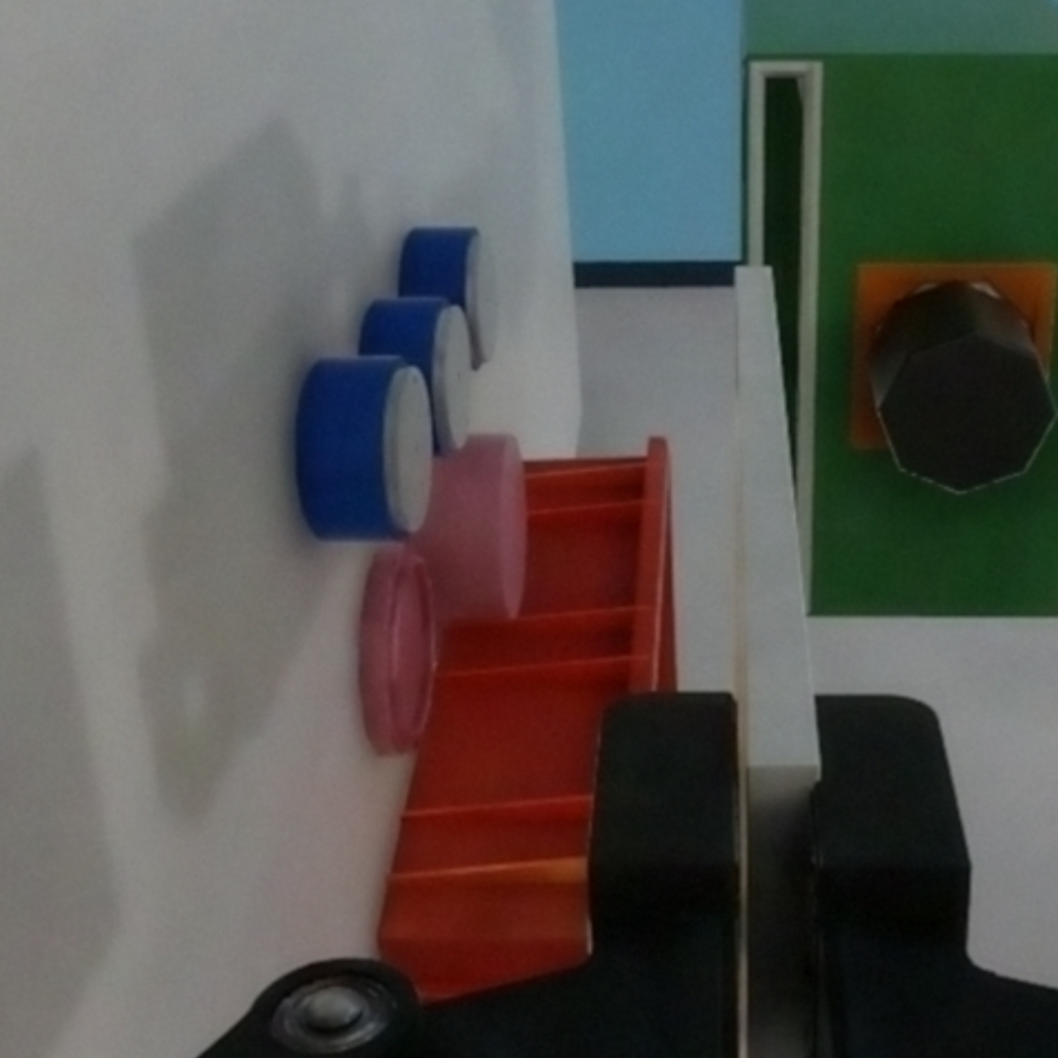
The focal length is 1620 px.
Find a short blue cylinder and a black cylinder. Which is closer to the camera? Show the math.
Short blue cylinder: pixel (336, 447), depth ≈ 36.1 cm
Black cylinder: pixel (970, 392), depth ≈ 21.0 cm
Depths: 21.0 < 36.1
Closer: black cylinder
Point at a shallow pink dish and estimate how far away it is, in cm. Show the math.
Position in the image: (396, 630)
Edge pixels: (396, 545), (396, 757)
Size in the image = 757 - 545 = 212 px
True size ≈ 5.7 cm
Depth = focal length * true size / size in the image = 1620 * 5.7 / 212 = 43.6 cm
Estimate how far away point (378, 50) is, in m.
0.452
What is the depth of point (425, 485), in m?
0.394
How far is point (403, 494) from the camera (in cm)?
36.8
